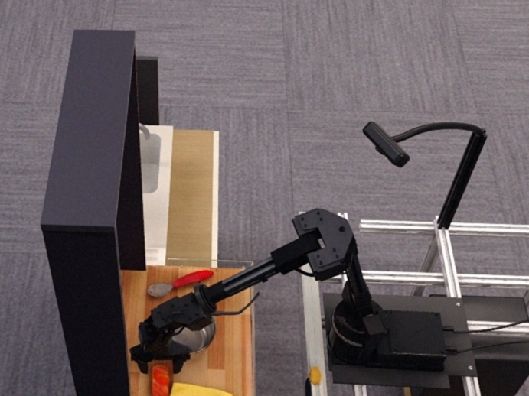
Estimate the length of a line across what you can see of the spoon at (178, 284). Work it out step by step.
Physical span ≈ 13.0 cm
Opposite edges: (148, 293), (213, 274)
Span in pixels = √((213 - 148)² + (293 - 274)²) = 68 px
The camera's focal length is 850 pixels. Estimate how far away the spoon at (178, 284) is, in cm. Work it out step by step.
Distance from the camera = focal length × physical span / span in pixels = 850 × 13.0 / 68 = 162.5 cm
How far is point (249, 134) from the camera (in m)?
2.652
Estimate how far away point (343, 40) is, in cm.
291.3
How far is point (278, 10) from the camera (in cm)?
302.0
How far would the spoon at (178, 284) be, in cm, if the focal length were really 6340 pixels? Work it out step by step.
Distance from the camera = focal length × physical span / span in pixels = 6340 × 13.0 / 68 = 1212.1 cm
